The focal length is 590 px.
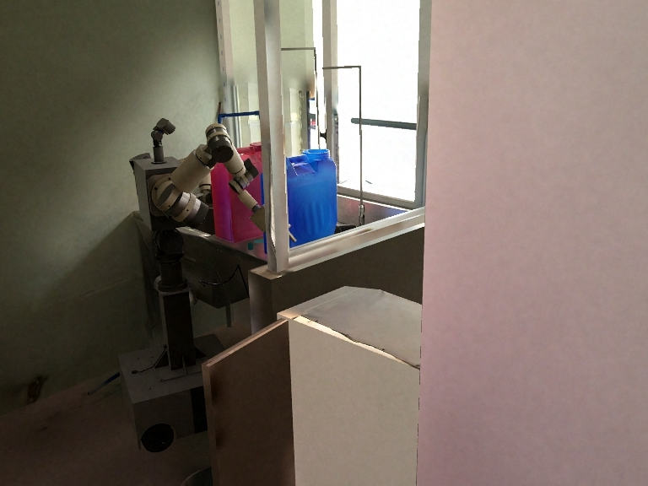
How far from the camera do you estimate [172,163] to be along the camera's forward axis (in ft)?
8.436

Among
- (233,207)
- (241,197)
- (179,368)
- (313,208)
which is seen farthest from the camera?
(179,368)

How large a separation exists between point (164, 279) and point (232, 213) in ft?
1.456

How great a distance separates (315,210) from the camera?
249.4cm

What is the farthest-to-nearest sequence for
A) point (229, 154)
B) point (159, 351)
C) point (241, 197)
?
point (159, 351), point (241, 197), point (229, 154)

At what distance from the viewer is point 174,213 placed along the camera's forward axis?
221.0 centimetres

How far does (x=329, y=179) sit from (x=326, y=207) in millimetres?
123

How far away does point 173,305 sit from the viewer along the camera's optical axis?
2.731 metres

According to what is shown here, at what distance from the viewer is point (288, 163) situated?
7.800ft

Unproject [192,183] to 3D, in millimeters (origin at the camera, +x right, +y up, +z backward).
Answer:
(-478, 217, -2152)

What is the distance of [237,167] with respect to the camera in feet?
7.386

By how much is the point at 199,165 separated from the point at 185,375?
3.743 feet

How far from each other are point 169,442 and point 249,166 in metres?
1.337

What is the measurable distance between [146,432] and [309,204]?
1.261 m

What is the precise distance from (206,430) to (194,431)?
5.6 cm

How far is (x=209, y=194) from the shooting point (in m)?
3.016

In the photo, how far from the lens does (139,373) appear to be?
9.245ft

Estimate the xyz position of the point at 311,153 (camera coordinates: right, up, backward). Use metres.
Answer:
(-0.051, 0.374, -2.484)

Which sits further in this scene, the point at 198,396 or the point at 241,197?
the point at 198,396

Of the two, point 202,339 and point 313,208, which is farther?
point 202,339

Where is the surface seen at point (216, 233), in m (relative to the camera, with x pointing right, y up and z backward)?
(-0.507, 0.046, -2.785)

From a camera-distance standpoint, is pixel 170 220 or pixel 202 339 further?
pixel 202 339

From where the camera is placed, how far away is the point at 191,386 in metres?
2.693
